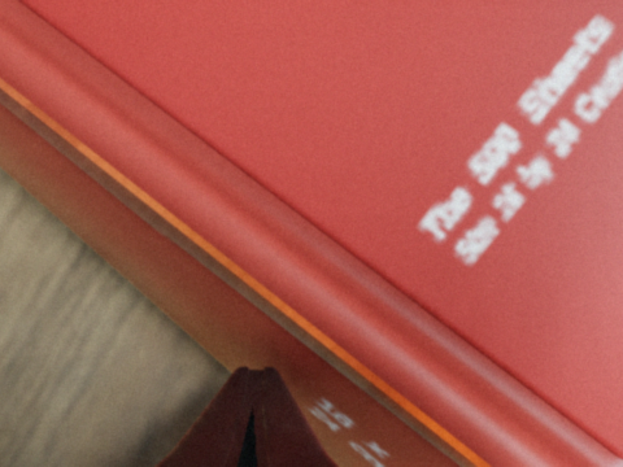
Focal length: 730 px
<question>Verify: the surface at [59, 236] has smaller depth from the camera than the surface at [357, 121].</question>
<answer>No</answer>
<question>What depth does the camera see the surface at [105, 48] at? Reply in plain English.</question>
<answer>Close to 3.9 in.</answer>
<question>I want to know how far the surface at [105, 48] is from the surface at [441, 139]. Reply in plain English.</question>
<answer>It's about 1.9 in.</answer>
<question>how far away is the surface at [358, 256] from the camera in this shot
Reply in plain English.</question>
<answer>Approximately 3.7 in.</answer>
<question>Guess how far the surface at [378, 14] is from the lens. Reply in plain English.</question>
<answer>I'd estimate 3.5 in.</answer>
<question>Tell me the distance from the viewpoint to the surface at [574, 299]. Reply in plain English.</question>
<answer>The surface at [574, 299] sits about 3.5 in away.</answer>
<question>I want to know how far the surface at [441, 139] is from the camera. Reply in plain English.</question>
<answer>The camera is 3.5 in from the surface at [441, 139].</answer>
